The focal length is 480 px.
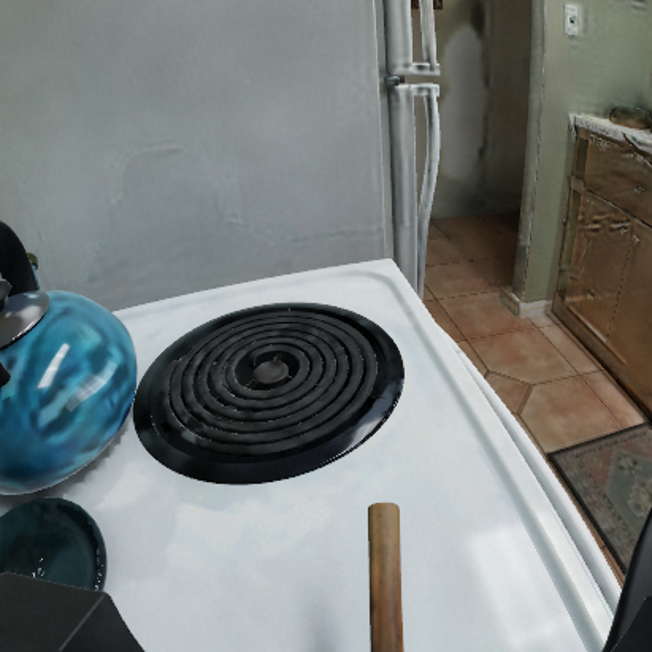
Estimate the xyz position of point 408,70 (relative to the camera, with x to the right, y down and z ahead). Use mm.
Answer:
(118, -397, 667)

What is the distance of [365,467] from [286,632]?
0.131m

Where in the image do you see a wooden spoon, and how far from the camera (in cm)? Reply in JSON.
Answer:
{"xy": [389, 519], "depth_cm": 19.5}

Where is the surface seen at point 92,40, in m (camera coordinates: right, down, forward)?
(-0.334, -0.419, 0.559)

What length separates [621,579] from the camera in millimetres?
983

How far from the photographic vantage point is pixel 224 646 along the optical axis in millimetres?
222

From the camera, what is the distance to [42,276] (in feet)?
2.372

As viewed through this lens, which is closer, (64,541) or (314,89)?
(64,541)

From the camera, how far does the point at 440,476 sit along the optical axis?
1.022ft

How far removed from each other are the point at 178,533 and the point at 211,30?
2.095 ft

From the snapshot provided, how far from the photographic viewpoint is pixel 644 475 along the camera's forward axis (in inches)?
49.32

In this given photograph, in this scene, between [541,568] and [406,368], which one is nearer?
[541,568]

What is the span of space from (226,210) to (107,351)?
43.9 cm

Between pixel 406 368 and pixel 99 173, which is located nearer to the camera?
pixel 406 368

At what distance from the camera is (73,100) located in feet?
1.960

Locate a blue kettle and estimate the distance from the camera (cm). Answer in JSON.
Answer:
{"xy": [83, 394], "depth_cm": 31.6}

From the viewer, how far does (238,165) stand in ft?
2.317

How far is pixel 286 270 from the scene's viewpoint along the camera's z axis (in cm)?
81.4

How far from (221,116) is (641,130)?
1.575 meters
